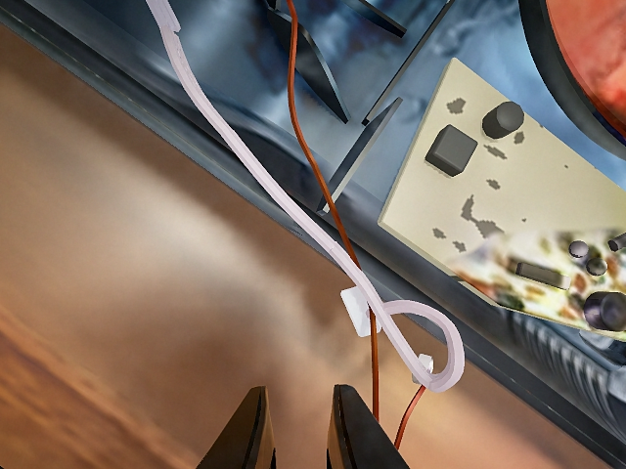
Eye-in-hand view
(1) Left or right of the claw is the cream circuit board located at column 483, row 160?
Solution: That's right.
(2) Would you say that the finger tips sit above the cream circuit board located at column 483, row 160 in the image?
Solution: No.
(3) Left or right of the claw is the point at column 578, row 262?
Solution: That's right.
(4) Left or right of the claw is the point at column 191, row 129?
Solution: That's left.
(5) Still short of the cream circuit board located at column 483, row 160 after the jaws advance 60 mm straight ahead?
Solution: Yes.
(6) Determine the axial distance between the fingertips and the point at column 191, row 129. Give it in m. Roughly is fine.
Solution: Around 0.04 m forward.
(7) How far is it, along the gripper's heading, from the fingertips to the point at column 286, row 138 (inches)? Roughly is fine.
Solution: 3 in forward.
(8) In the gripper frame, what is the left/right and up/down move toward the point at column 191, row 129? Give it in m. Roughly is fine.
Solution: Move the gripper 0.03 m left and 0.05 m up.
